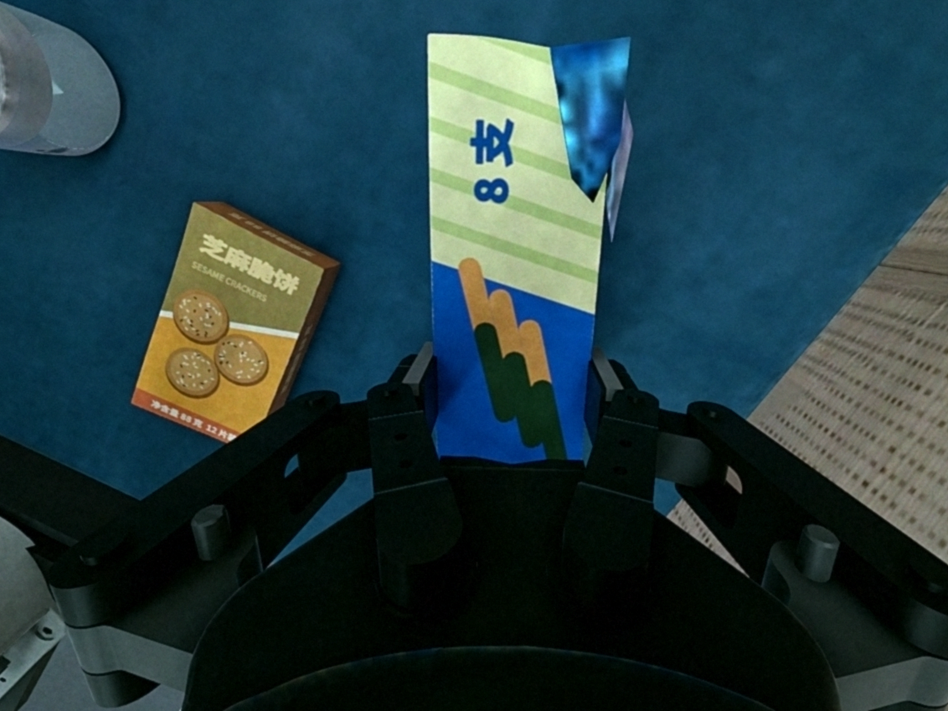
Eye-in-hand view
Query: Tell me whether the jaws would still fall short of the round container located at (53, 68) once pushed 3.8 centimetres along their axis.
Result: Yes.
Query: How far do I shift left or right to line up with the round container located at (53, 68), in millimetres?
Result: Something like 238 millimetres to the left.
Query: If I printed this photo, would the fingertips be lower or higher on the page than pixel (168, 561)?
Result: The fingertips are higher in the photo.
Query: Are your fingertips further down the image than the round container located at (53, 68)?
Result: Yes.
